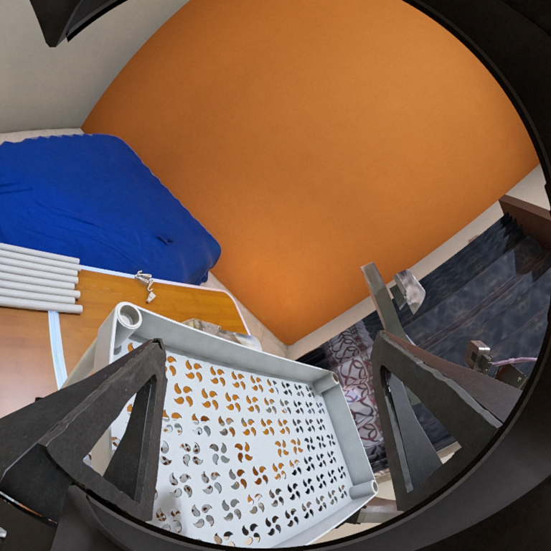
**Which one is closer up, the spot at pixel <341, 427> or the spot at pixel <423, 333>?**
spot at pixel <341, 427>

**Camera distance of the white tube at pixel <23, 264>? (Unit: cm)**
35.0

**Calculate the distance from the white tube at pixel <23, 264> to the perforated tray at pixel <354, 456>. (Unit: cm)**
63.3

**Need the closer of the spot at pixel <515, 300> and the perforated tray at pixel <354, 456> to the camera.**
perforated tray at pixel <354, 456>

